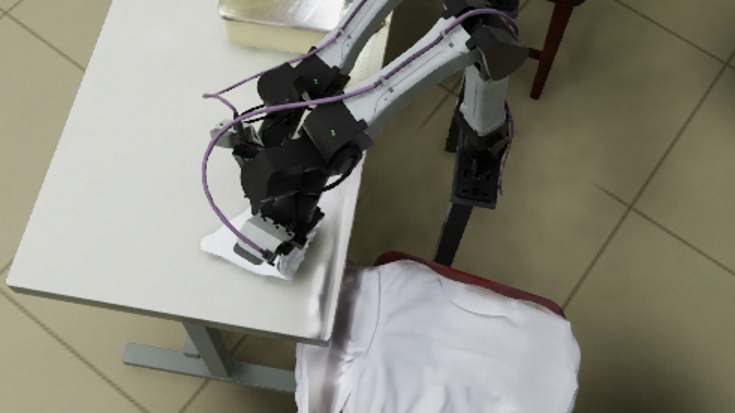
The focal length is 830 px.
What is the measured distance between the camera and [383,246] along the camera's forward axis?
7.211ft

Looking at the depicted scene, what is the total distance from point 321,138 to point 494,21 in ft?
0.927

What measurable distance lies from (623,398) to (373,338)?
942mm

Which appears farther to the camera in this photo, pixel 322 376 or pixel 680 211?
pixel 680 211

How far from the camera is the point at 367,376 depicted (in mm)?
1367

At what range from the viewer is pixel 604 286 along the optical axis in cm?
217.6

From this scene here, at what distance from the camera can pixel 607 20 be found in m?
2.534

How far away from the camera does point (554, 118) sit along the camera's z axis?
2.381 m

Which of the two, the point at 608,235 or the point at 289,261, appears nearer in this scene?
the point at 289,261

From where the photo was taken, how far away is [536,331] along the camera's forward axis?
143.3 centimetres

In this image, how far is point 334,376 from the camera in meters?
1.391

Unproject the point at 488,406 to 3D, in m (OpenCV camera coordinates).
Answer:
(0.197, 0.324, 1.354)

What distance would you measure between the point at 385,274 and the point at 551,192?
3.151 ft

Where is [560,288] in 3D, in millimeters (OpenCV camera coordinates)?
(504, 213, 2169)

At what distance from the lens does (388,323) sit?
55.23 inches

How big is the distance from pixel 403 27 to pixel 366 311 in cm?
128.8

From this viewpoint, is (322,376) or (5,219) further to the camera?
(5,219)
